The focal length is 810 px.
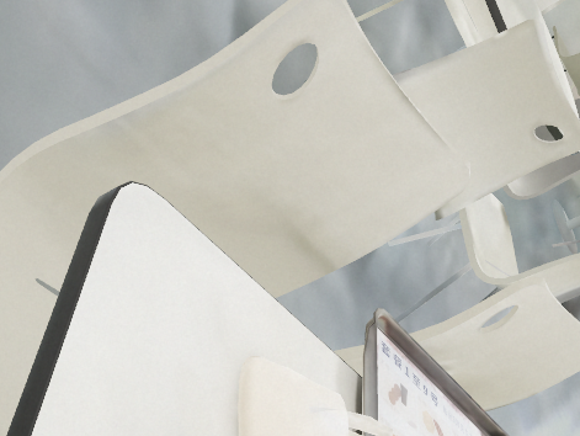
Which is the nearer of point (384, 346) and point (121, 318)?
point (121, 318)

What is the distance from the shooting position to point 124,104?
0.887 m

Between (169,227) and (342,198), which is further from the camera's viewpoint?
(342,198)

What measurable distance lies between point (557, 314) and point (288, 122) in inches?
21.94

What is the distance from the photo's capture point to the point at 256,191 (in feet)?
3.280

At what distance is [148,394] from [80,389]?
63 mm

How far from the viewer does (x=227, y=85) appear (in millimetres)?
863

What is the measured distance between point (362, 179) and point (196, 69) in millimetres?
257

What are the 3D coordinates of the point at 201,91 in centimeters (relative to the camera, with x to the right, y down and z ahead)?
(-9.4, -13.2, 86.3)

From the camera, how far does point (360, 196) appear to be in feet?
3.309

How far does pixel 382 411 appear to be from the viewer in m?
0.828

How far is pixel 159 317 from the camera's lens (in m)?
0.596

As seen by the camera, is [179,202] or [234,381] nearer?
[234,381]

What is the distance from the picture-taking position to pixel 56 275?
97.4 centimetres

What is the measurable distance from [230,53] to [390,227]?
32.9 cm

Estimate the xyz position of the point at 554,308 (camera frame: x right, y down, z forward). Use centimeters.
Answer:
(38.9, 13.4, 120.0)

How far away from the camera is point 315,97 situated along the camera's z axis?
906 mm

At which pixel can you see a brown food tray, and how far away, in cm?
(419, 355), 93.7 cm
